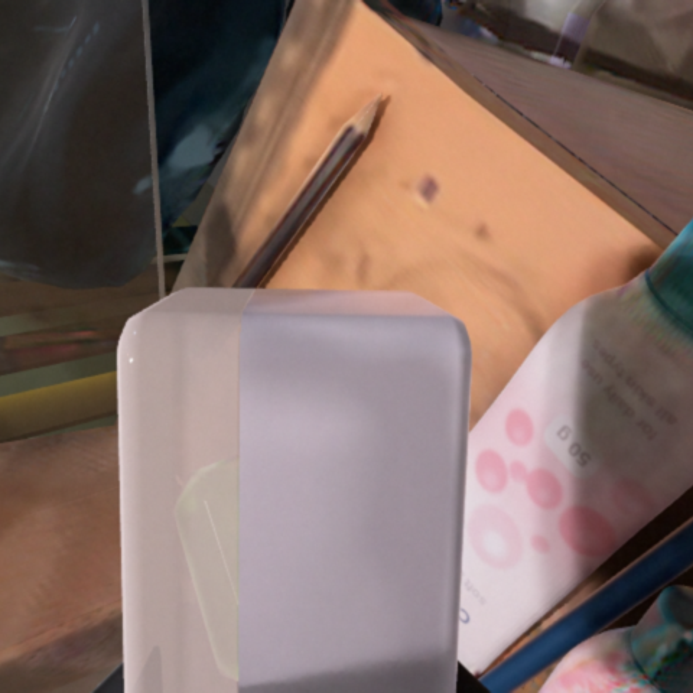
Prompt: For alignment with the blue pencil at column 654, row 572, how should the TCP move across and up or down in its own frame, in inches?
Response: It's 3.2 in to the right and 1.0 in down.

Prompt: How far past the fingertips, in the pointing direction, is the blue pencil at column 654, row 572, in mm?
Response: 61 mm ahead.

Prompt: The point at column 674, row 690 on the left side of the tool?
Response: No

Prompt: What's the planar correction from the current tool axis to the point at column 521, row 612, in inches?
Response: Aligning the claw with the point at column 521, row 612 in the end effector's frame takes 2.3 in to the right and 2.0 in down.

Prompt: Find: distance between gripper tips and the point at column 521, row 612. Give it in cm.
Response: It's 11.0 cm.

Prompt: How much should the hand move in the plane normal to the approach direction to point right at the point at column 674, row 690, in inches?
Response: To line the gripper up with the point at column 674, row 690 in its own frame, it should move 3.1 in to the right and 1.6 in down.

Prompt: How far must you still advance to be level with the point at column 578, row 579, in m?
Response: About 0.071 m along the axis.

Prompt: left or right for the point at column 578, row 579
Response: right

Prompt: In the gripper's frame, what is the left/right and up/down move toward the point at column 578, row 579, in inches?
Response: The alignment correction needed for the point at column 578, row 579 in the tool frame is 2.7 in to the right and 1.4 in down.

